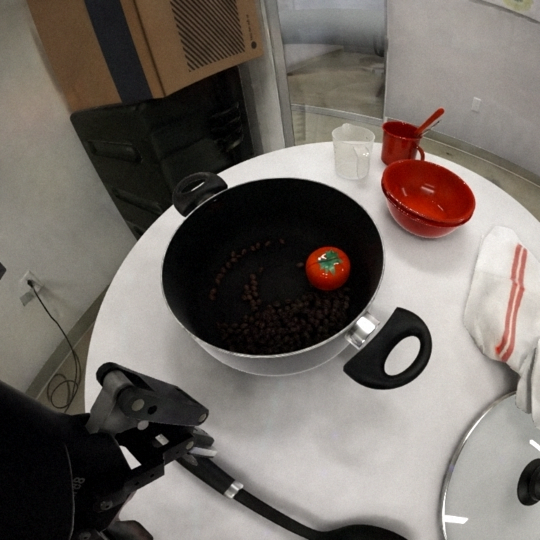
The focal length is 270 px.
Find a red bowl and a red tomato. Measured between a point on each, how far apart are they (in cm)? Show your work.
Red bowl: pixel (443, 188), depth ≈ 40.5 cm
Red tomato: pixel (332, 274), depth ≈ 32.6 cm
Offset across the image ≈ 28.0 cm
Depth offset = 40.5 - 32.6 = 7.9 cm
Total distance = sqrt(offset across the image^2 + depth offset^2) = sqrt(28.0^2 + 7.9^2) = 29.1 cm
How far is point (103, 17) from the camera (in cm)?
29.7
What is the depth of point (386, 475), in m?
0.215
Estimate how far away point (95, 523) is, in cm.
6.8
